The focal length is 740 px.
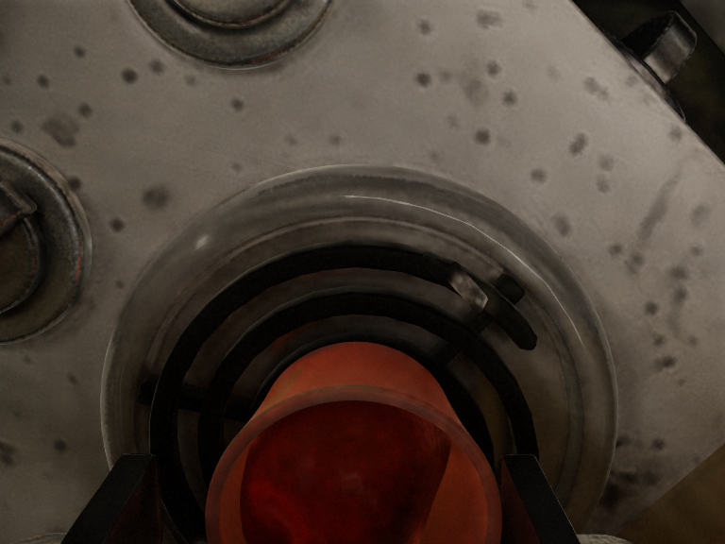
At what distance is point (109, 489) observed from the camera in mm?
137

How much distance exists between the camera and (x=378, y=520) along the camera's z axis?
0.13 metres

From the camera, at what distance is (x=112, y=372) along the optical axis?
185 mm

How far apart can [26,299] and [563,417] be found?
0.459 feet

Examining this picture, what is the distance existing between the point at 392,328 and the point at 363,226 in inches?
1.06

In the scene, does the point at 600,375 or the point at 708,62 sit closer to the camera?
the point at 600,375

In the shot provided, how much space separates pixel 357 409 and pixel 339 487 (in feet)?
0.05

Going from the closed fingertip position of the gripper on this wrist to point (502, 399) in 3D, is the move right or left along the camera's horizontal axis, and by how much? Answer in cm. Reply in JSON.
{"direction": "right", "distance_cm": 4.1}

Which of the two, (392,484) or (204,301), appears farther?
(204,301)

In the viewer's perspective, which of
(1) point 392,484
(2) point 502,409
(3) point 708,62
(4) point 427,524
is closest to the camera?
(1) point 392,484

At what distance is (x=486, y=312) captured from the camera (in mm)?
173

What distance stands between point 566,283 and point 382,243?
46 millimetres

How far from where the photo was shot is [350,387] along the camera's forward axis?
0.13 meters

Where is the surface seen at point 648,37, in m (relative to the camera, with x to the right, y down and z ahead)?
(0.084, -0.069, 0.217)

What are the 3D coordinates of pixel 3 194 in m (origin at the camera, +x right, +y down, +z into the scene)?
(-0.083, -0.018, 0.170)

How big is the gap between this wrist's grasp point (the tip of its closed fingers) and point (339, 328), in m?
0.04

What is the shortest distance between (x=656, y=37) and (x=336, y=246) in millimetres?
115

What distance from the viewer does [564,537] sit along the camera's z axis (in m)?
0.12

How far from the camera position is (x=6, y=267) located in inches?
6.99

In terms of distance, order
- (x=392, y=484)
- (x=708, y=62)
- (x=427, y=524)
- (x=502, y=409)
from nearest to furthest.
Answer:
(x=392, y=484), (x=427, y=524), (x=502, y=409), (x=708, y=62)

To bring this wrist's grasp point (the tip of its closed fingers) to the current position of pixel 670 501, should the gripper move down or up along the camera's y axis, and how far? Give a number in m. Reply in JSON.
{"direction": "down", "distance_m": 0.019}

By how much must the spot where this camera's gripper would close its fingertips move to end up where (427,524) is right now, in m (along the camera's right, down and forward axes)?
(0.021, 0.014, 0.005)

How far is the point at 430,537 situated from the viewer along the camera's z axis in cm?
16.3

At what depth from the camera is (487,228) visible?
174 mm

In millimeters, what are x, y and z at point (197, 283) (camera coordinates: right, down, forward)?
(-40, 3, 181)

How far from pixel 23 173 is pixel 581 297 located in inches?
5.46

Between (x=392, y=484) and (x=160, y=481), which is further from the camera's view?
(x=160, y=481)
